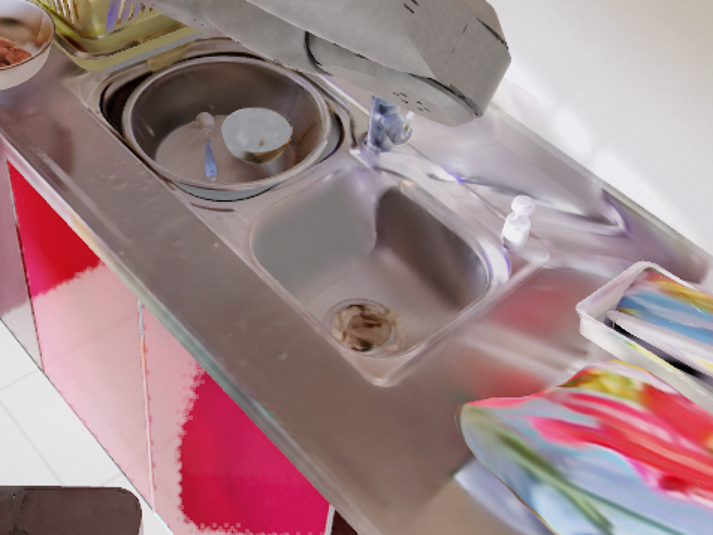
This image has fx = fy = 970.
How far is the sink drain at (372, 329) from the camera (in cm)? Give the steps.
Physical size ~ 6.5 cm
Opposite edges: (346, 329), (391, 329)
Size in pixels = 391 - 346 = 45 px
Depth = focal length * physical size / size in pixels = 970 * 6.5 / 45 = 140.1 cm
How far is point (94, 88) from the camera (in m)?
1.502
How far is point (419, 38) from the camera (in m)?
0.732
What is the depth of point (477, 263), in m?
1.377
